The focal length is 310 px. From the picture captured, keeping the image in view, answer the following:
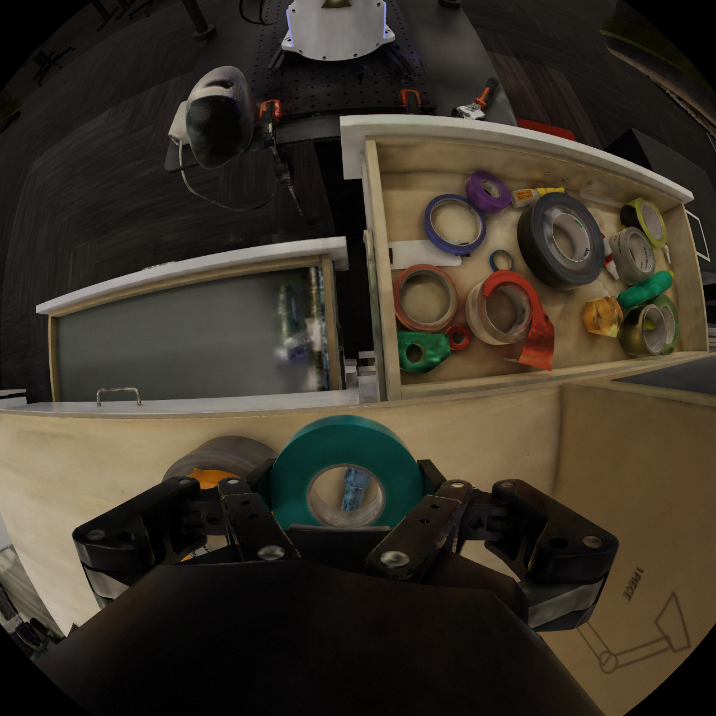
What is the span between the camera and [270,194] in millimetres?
1117

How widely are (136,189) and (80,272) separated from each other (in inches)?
21.05

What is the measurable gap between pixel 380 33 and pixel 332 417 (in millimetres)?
552

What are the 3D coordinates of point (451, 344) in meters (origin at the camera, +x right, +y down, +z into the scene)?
(0.125, -0.018, 0.397)

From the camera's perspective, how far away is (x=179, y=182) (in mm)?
1113

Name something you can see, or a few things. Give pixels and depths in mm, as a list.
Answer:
- purple tape roll [497, 188]: 385 mm
- large dark tape roll [539, 221]: 358 mm
- clear tape roll [624, 259]: 371 mm
- adjustable wrench [475, 111]: 350 mm
- red tape dispenser [532, 352]: 357 mm

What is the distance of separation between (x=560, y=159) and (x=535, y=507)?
502 millimetres

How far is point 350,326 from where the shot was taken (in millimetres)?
1127

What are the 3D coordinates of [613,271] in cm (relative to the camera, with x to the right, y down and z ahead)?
(45.1, -15.2, 39.4)

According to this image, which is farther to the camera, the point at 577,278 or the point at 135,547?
the point at 577,278

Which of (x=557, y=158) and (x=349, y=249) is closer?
(x=557, y=158)

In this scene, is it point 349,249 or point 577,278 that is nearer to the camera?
point 577,278

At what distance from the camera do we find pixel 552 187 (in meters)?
0.407

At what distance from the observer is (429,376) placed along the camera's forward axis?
1.346 feet

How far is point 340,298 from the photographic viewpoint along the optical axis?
1125 millimetres

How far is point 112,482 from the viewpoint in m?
0.261

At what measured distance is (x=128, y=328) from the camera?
1.615 ft

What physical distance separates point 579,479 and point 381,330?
0.903ft
